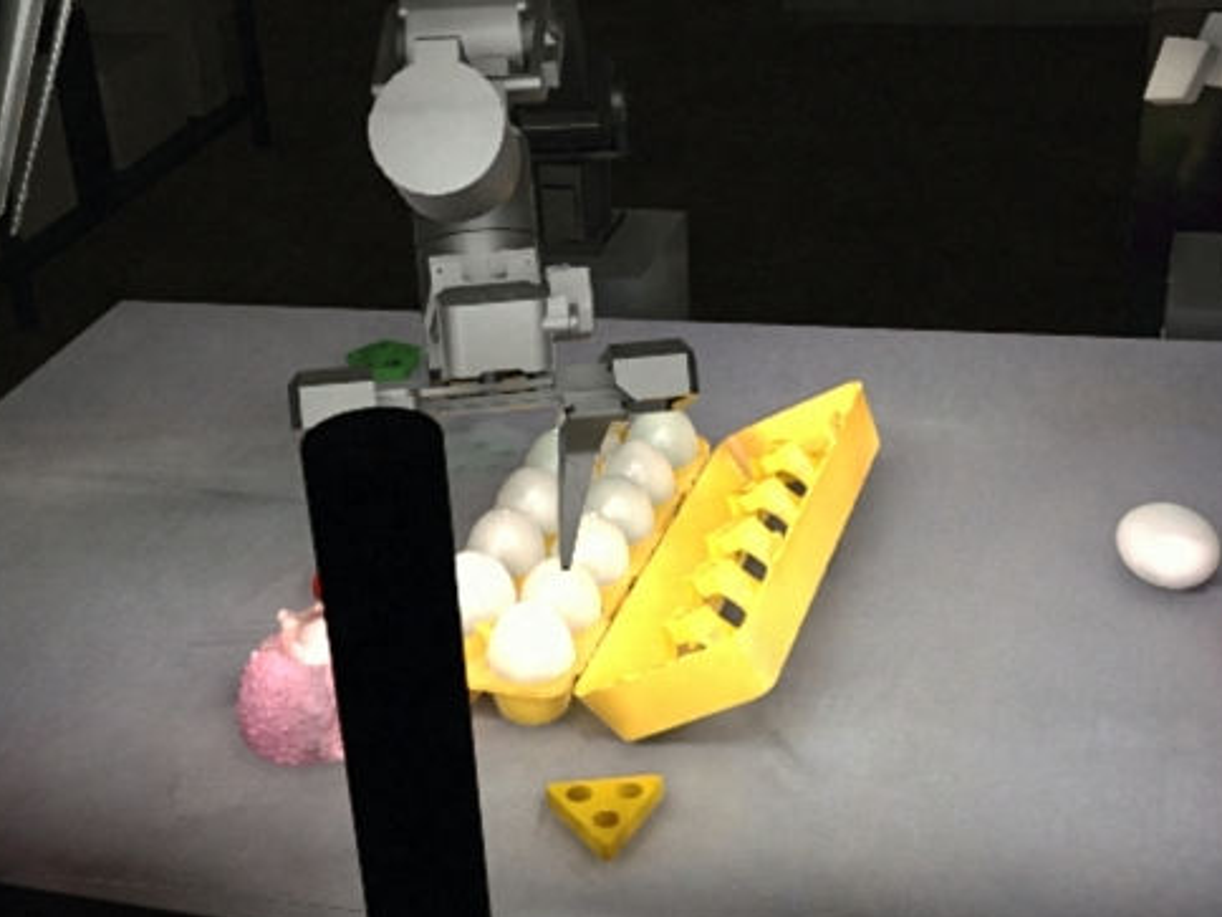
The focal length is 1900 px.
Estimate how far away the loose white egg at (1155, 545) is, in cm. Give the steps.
Real size ≈ 4.8 cm
Endpoints: (1119, 545), (1219, 545)
Size in the image = 1219 - 1119 = 100 px
Depth = focal length · real size / size in the image = 1900 · 4.8 / 100 = 91.2 cm
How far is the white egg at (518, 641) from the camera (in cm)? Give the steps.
Real size ≈ 3.9 cm
Endpoints: (489, 641), (573, 641)
Size in the image = 573 - 489 = 84 px
Depth = focal length · real size / size in the image = 1900 · 3.9 / 84 = 88.2 cm
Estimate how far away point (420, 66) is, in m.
0.792
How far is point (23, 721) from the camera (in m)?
0.935
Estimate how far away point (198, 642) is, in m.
0.985
